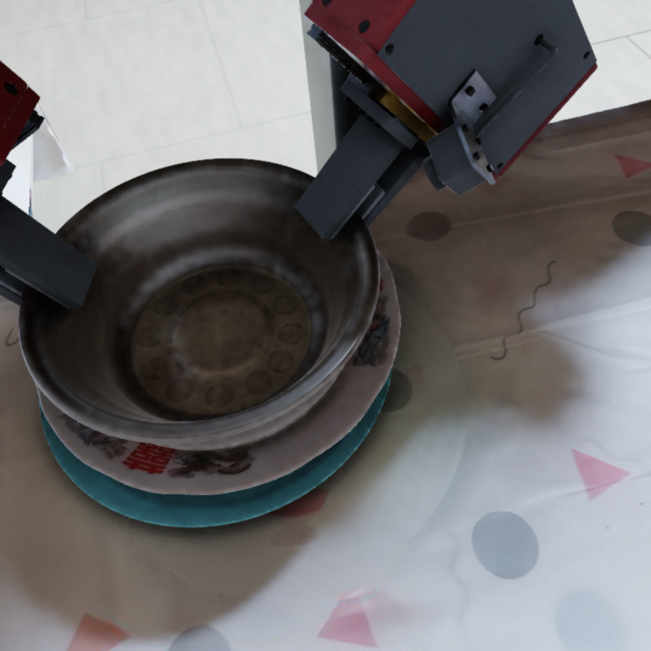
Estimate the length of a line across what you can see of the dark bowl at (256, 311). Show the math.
Real span ≈ 17.5 cm
Edges: (20, 345), (377, 256)
Span in pixels = sqrt((377 - 20)^2 + (345 - 256)^2) = 368 px
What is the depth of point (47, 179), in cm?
158.1
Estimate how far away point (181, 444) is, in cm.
28.3
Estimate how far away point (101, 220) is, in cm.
32.6
